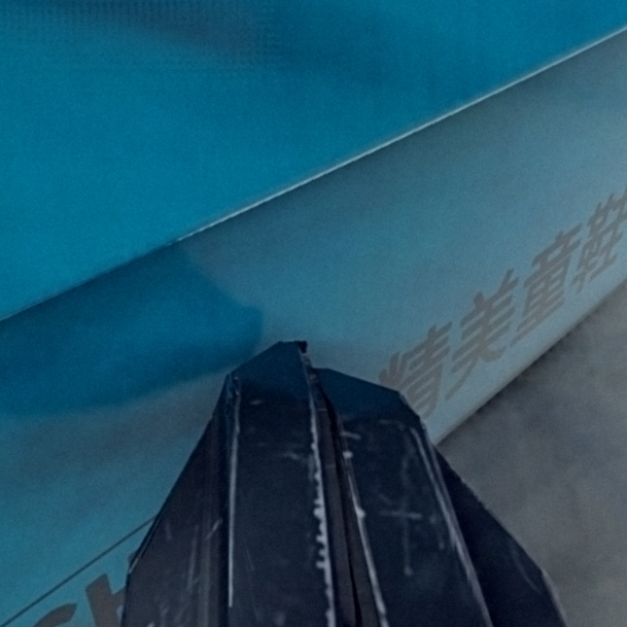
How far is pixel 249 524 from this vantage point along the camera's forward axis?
0.06 m

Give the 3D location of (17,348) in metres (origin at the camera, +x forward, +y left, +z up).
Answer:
(0.081, 0.026, -0.003)

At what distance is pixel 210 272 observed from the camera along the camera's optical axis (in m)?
0.10

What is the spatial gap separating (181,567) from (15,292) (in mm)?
24

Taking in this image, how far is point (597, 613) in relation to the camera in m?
0.14

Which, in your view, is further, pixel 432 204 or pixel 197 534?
pixel 432 204

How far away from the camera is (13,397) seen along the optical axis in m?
0.08

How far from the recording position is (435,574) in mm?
62

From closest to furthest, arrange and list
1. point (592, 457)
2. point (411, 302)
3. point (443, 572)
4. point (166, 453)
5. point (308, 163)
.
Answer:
point (443, 572), point (308, 163), point (166, 453), point (411, 302), point (592, 457)

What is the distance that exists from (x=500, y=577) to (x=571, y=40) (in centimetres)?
6.5

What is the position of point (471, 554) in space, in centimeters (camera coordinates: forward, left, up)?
(7.3, -1.3, -1.9)

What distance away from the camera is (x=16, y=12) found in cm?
6.1

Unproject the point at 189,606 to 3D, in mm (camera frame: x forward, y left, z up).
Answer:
(66, 9, -21)

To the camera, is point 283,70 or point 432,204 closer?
point 283,70

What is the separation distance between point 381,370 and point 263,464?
2.61 inches

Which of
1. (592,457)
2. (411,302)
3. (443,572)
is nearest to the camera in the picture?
(443,572)

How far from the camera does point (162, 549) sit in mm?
71

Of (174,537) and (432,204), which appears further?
(432,204)

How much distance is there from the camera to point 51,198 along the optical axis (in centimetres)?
6.7

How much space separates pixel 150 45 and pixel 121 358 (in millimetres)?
34

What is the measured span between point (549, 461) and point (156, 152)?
0.11m

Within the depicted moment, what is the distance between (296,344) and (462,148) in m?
0.04

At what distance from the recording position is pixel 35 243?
0.222 feet
